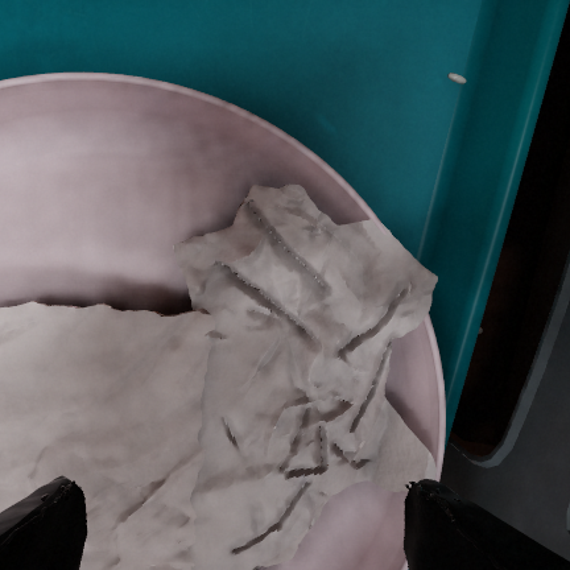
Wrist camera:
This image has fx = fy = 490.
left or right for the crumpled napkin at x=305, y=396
right
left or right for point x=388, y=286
right
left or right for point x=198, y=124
left
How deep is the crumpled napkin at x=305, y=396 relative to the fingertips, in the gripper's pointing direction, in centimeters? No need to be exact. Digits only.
5
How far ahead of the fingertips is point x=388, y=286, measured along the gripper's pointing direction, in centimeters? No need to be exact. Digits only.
5
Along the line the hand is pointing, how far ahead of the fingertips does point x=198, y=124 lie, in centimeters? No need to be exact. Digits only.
7
